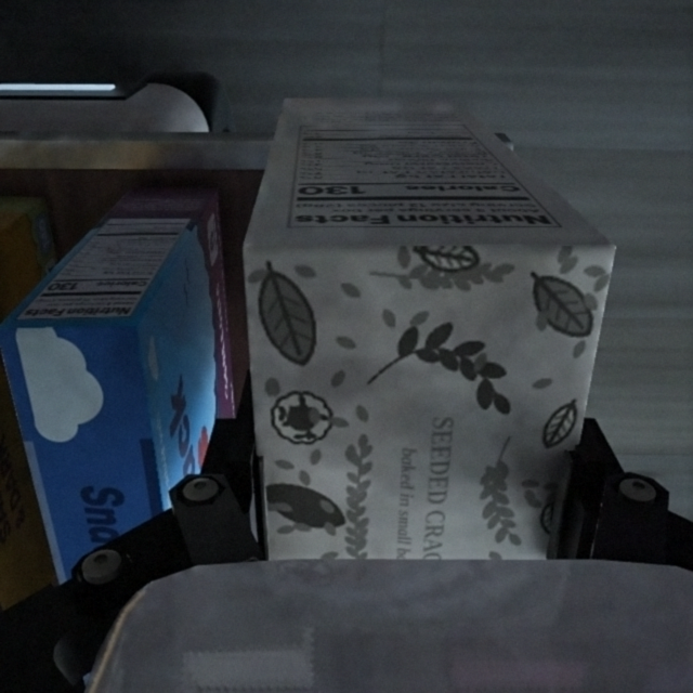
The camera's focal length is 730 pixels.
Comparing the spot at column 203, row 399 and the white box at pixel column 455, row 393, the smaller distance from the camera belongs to the white box at pixel column 455, row 393.
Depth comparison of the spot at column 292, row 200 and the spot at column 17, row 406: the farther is the spot at column 17, row 406.
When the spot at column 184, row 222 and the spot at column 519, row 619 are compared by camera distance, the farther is the spot at column 184, row 222.
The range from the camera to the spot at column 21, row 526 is 0.287 meters.
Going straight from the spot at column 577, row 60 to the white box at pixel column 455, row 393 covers 0.627 meters.
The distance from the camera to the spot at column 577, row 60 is 0.673 meters.
